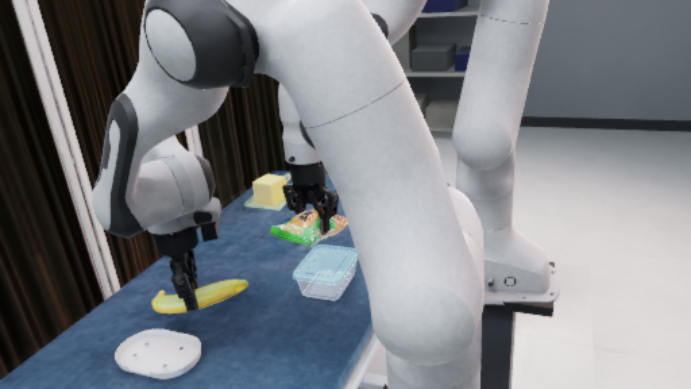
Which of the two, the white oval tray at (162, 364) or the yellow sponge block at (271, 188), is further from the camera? the yellow sponge block
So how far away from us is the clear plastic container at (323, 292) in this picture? approx. 112.8 cm
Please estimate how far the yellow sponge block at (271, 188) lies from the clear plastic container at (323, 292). approx. 51.4 cm
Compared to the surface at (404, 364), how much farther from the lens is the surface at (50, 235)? approx. 50.0 cm
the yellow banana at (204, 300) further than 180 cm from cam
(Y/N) N
